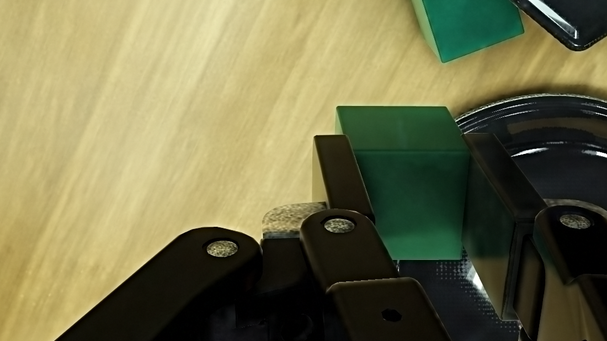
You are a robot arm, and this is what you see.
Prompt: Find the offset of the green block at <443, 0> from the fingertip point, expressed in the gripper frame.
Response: 1.0 inches right, then 0.8 inches up, then 2.9 inches forward

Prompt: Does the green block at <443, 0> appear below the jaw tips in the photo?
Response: no

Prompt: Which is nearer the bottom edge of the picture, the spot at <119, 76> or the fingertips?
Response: the fingertips

